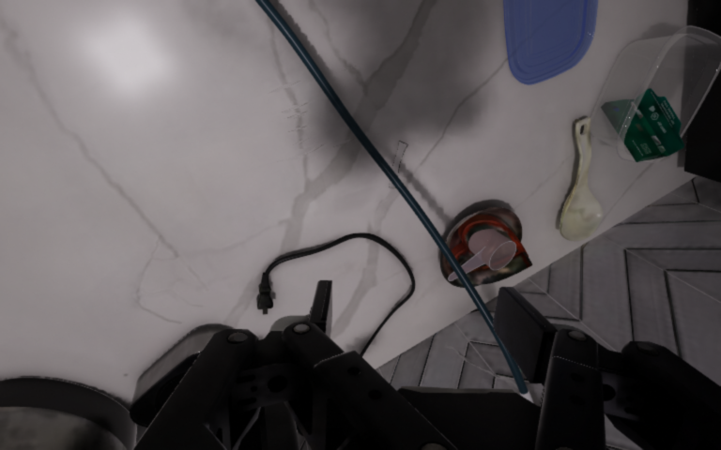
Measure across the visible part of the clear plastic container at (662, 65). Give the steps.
Physical size: about 12.2 cm
Edge pixels: (613, 66), (697, 111)
Size in pixels = sqrt((697 - 613)^2 + (111 - 66)^2) = 95 px
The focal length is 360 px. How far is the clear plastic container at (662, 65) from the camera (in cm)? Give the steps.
Depth = focal length * physical size / size in pixels = 360 * 12.2 / 95 = 46.2 cm
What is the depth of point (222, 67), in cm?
32.9
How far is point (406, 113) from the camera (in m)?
0.41
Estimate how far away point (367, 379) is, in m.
0.09
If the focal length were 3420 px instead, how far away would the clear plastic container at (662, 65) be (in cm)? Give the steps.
Depth = focal length * physical size / size in pixels = 3420 * 12.2 / 95 = 439.2 cm
